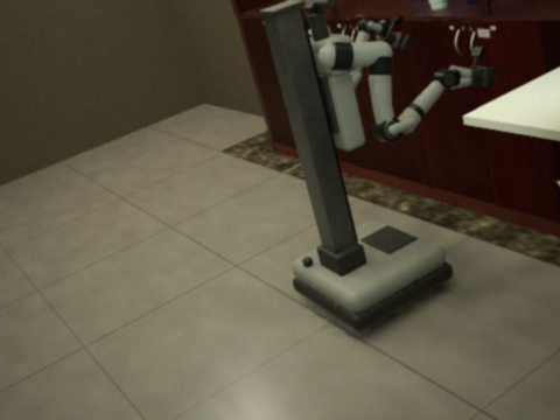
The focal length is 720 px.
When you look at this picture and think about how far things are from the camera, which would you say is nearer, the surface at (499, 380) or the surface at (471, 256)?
The surface at (499, 380)

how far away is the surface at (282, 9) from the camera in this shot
2.41 meters

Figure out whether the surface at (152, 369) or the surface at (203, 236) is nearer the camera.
The surface at (152, 369)

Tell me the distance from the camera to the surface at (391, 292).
2.71 meters

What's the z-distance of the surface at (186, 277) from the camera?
3.57 meters

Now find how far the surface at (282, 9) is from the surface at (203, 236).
1.81 meters

